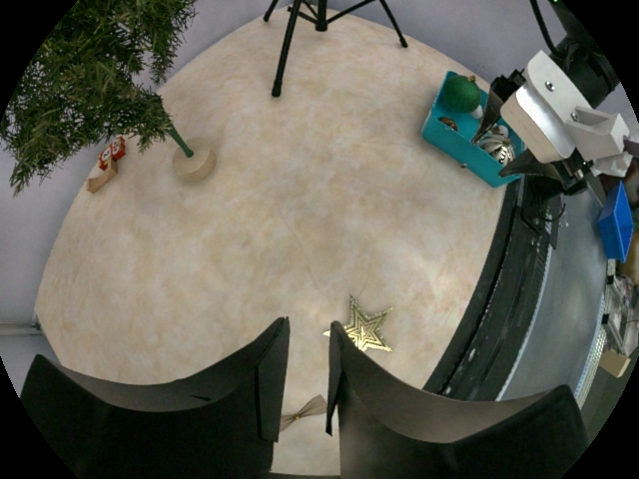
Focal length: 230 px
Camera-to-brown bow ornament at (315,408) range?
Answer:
9.4 inches
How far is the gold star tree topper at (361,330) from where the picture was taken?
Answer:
10.3 inches
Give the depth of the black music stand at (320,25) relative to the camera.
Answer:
12.5 inches
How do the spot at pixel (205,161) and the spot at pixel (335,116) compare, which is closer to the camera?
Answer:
the spot at pixel (205,161)
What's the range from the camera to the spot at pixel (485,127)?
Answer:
6.5 inches
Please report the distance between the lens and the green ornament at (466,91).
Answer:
11.3 inches
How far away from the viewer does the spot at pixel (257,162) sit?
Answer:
12.3 inches
